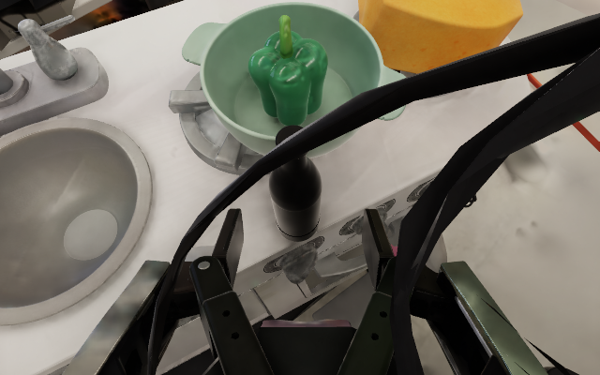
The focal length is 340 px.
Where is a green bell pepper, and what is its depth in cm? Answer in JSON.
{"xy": [272, 70], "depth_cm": 20.7}
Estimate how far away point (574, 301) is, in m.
1.09
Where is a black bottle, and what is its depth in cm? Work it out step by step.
Position in the image: (304, 204)
Edge pixels: (273, 203), (321, 192)
Span in the image = sqrt((321 - 273)^2 + (203 - 192)^2) = 49 px
Actual span: about 3.0 cm
Distance = focal length * actual span / span in the image = 340 * 3.0 / 49 = 20.8 cm
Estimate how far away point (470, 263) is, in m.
1.14
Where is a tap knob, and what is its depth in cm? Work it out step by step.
Position in the image: (56, 66)
Edge pixels: (46, 24), (49, 77)
Span in the image = sqrt((49 - 46)^2 + (77 - 24)^2) = 53 px
Actual span: about 4.3 cm
Distance = focal length * actual span / span in the image = 340 * 4.3 / 53 = 27.6 cm
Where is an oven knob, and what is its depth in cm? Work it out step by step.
Position in the image: (296, 268)
Edge pixels: (285, 274), (317, 252)
Span in the image = sqrt((317 - 285)^2 + (274 - 252)^2) = 39 px
Actual span: about 3.3 cm
Distance = focal length * actual span / span in the image = 340 * 3.3 / 39 = 28.8 cm
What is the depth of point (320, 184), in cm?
19.5
